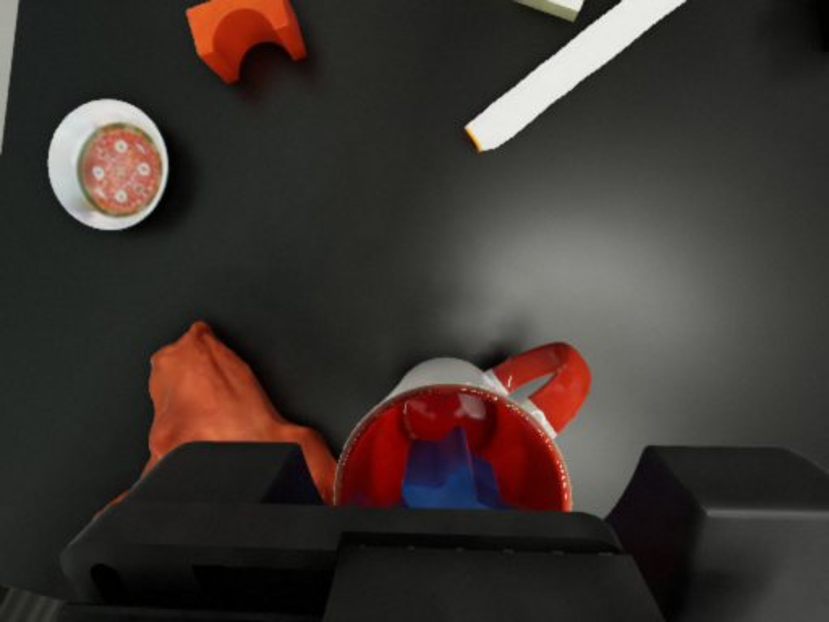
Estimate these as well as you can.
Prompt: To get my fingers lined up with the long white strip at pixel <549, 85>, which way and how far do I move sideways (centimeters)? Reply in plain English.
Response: 6.1 cm to the right to line up with the long white strip at pixel <549, 85>.

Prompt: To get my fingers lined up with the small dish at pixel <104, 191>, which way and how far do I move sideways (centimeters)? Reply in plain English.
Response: 24.6 cm to the left to line up with the small dish at pixel <104, 191>.

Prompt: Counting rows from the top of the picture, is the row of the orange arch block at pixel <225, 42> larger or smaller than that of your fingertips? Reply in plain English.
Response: The row number is smaller for the orange arch block at pixel <225, 42>.

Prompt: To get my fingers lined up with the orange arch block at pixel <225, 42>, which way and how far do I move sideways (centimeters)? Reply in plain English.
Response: 14.7 cm to the left to line up with the orange arch block at pixel <225, 42>.

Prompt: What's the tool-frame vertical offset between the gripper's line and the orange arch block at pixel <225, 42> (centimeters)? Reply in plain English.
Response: I'd say 20.8 cm up.

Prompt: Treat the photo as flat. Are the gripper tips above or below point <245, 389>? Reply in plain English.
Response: In the photo, the gripper tips are below point <245, 389>.

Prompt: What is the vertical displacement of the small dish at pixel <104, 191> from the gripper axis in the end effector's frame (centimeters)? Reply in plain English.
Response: Approximately 11.8 cm up.

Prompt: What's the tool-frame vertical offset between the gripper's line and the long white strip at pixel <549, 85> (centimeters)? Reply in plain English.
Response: Around 18.2 cm up, I think.

